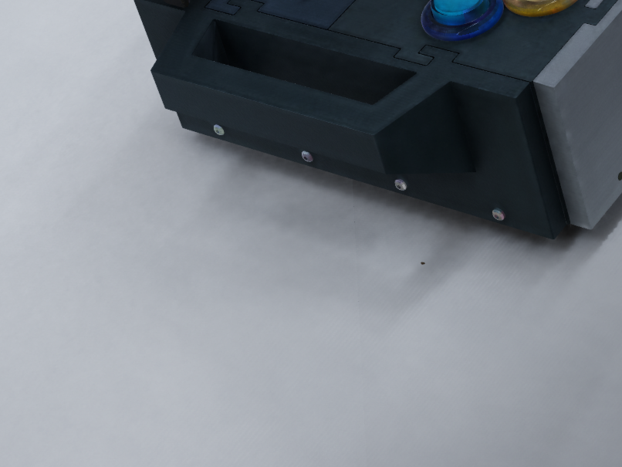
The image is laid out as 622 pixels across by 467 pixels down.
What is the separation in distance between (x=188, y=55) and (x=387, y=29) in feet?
0.276

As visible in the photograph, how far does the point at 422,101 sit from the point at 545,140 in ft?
0.170

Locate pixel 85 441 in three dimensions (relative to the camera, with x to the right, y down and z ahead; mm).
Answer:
(-90, 83, 1020)

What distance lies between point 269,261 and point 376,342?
75mm

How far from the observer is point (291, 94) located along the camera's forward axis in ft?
3.301

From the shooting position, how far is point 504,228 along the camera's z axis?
1.048 meters

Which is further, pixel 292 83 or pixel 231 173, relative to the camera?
pixel 231 173

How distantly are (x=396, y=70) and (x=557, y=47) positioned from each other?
0.065 metres

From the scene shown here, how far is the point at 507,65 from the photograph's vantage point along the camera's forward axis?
38.74 inches

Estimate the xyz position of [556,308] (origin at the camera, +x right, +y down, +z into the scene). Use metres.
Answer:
(0.096, 0.029, 1.006)

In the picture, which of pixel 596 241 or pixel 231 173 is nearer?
pixel 596 241

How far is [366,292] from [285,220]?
65 mm

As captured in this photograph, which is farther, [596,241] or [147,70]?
[147,70]

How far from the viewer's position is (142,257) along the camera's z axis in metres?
1.094

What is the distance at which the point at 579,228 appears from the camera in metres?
1.036

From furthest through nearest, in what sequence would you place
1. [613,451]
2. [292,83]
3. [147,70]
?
[147,70]
[292,83]
[613,451]

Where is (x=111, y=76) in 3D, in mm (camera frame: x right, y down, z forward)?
(-93, -73, 1196)

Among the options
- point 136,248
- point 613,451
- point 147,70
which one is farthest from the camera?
point 147,70

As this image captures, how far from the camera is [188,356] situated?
1.041 m

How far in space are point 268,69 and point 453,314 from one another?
13.1 cm

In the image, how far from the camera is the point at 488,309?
1015 mm

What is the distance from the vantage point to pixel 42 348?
106.8cm

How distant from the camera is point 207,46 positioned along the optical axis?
105.5cm
